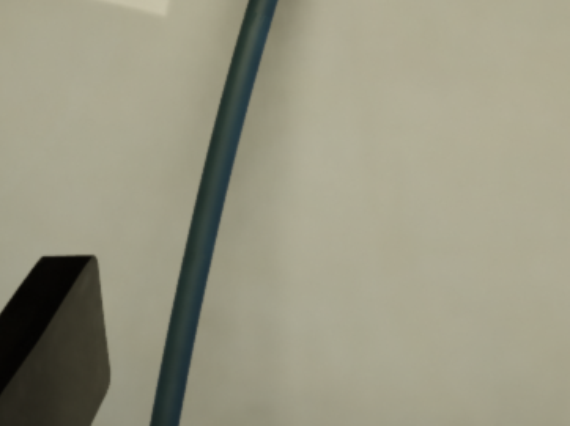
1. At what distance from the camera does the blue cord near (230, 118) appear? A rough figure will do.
I'd say 29 cm.
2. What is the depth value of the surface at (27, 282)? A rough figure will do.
It's 13 cm away.
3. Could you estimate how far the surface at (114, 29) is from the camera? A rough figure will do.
It's 32 cm away.
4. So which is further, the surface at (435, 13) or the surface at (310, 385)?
The surface at (310, 385) is further away.
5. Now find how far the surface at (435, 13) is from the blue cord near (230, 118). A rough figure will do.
~8 cm
